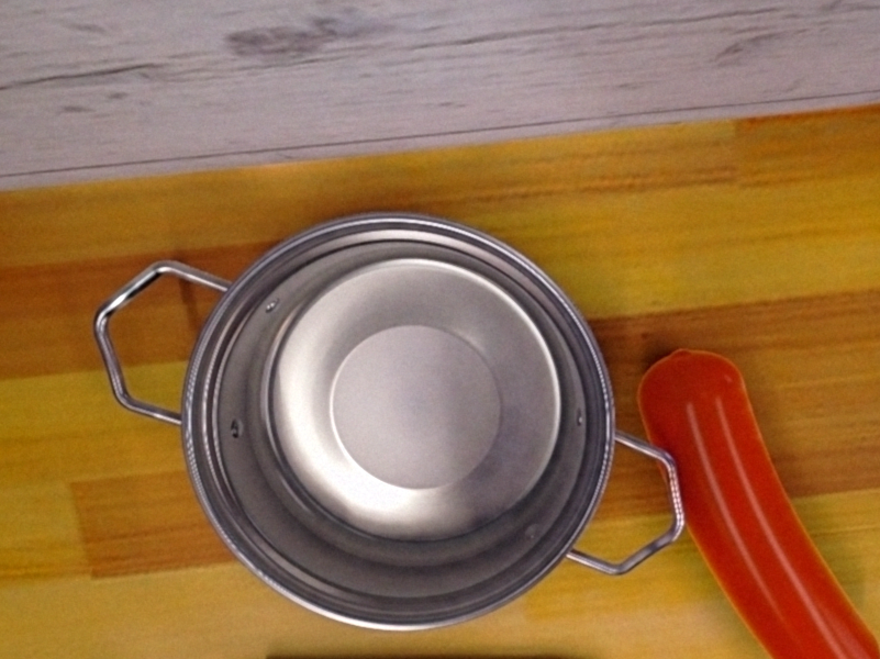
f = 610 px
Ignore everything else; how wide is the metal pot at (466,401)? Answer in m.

0.099 m

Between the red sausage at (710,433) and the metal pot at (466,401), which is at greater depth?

The metal pot

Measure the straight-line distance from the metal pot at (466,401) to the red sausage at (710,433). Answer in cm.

6.5 cm

